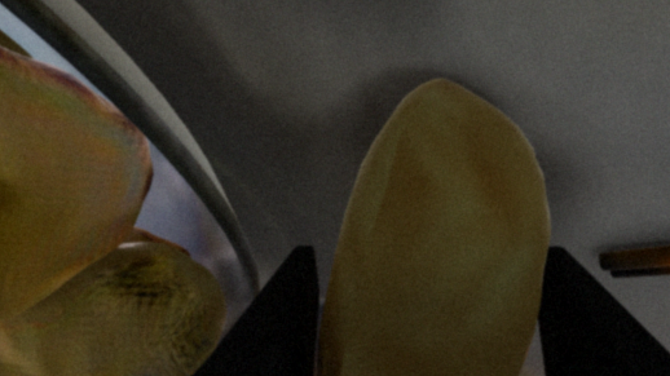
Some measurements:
Operator: Determine whether the point at (131, 142) or the point at (361, 362) is closer to the camera.
Robot: Pretty sure it's the point at (361, 362).
Operator: Compute the depth of the point at (16, 61) in camera coordinates. Answer in cm.
Robot: 8.5 cm from the camera.
Operator: Estimate the camera's range to the point at (413, 145). Answer in cm.
Robot: That's 7.5 cm.
